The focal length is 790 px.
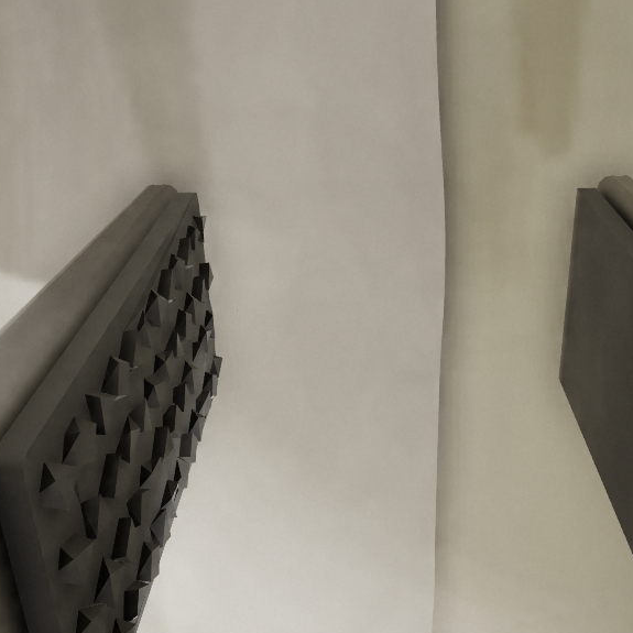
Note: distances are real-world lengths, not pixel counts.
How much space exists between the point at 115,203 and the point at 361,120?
1.36 inches

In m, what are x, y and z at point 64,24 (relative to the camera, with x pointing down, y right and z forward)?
(-0.035, -0.030, 0.097)

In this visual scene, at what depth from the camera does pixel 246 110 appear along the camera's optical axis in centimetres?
10.0

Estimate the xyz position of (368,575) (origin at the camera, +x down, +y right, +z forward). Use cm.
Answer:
(4.4, 0.9, 13.6)

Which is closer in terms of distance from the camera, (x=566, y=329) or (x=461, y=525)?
(x=566, y=329)

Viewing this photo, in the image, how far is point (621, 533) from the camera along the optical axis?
0.431ft

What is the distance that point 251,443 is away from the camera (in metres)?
0.125

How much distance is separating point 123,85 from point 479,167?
0.047 metres

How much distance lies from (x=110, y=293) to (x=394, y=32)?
52 millimetres

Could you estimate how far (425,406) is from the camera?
118 millimetres

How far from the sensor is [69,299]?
6.2 centimetres

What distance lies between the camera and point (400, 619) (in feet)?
0.455

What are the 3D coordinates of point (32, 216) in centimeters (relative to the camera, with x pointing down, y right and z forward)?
(-1.3, -3.8, 10.8)

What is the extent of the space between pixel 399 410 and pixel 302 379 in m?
0.015

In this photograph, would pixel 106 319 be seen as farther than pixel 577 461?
No

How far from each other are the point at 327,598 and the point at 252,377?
0.046m

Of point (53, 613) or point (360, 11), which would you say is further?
point (360, 11)

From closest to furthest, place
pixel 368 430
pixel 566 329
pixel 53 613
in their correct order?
pixel 53 613
pixel 566 329
pixel 368 430

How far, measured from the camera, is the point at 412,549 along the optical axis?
13.2 cm

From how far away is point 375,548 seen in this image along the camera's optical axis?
0.435 feet

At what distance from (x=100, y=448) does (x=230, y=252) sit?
5.6 centimetres

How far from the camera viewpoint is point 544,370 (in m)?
0.119

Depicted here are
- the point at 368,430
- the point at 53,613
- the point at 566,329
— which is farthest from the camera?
the point at 368,430
